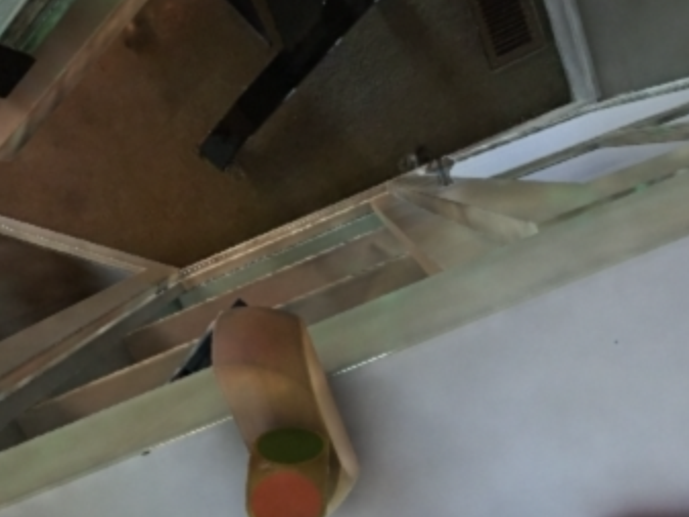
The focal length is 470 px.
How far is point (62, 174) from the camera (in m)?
1.180
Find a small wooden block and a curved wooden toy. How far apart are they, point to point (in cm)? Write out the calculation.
Small wooden block: at (295, 454), depth ~ 11.3 cm
Curved wooden toy: at (264, 358), depth ~ 12.5 cm
Gap across the image ~ 2.3 cm
Depth gap = 12.5 - 11.3 = 1.2 cm
Straight-line distance = sqrt(gap across the image**2 + depth gap**2) = sqrt(2.3**2 + 1.2**2) = 2.6 cm
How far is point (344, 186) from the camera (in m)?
1.192
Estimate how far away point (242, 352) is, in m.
0.125
